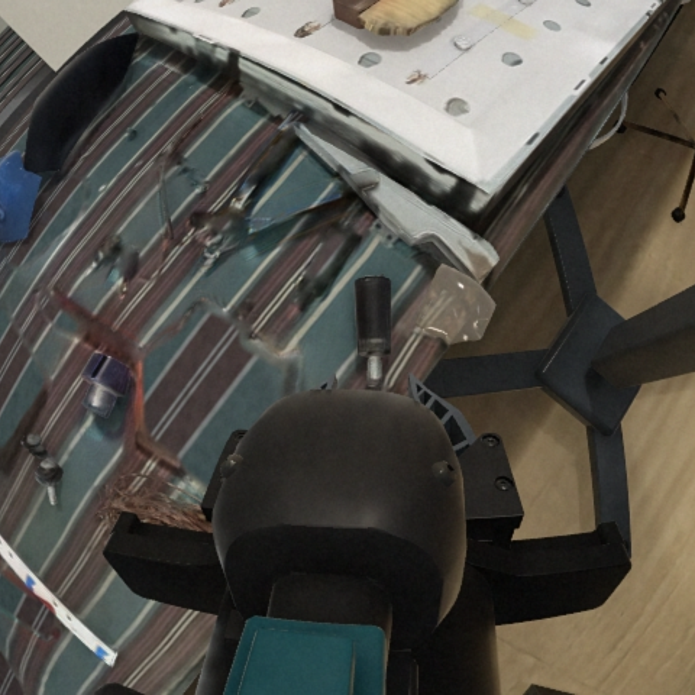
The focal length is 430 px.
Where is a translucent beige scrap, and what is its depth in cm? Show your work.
Location: (442, 314)
Edges: (427, 294), (489, 322)
Apparent size = sqrt((489 - 427)^2 + (322 - 294)^2) = 68 px
Real size ≈ 3.8 cm
Depth = focal length * real size / apparent size = 430 * 3.8 / 68 = 24.0 cm
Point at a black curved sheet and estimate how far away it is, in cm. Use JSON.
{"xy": [106, 64], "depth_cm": 26.1}
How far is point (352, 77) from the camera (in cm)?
26.0
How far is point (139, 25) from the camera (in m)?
0.296
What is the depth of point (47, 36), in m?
0.278
